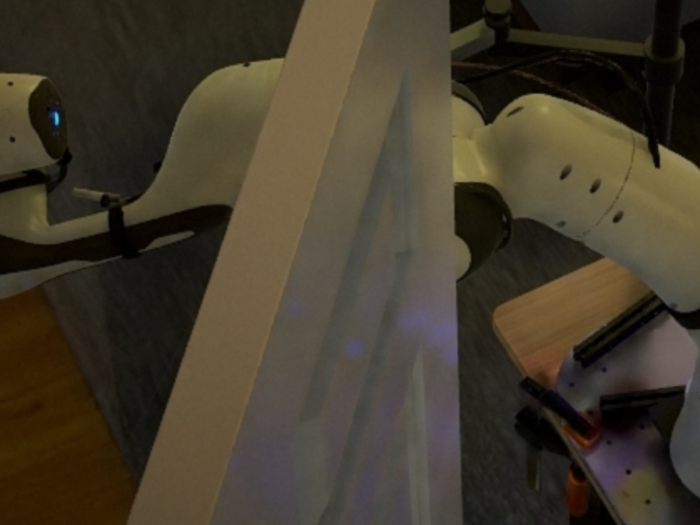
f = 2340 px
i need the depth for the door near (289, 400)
114 cm
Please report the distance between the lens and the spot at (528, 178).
202 cm
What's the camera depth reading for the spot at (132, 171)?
366 cm
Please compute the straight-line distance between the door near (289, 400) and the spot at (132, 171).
255 cm
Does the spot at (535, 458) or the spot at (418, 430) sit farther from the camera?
the spot at (535, 458)
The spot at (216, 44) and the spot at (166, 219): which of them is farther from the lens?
the spot at (216, 44)
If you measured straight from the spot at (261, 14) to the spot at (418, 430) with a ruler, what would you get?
226 cm
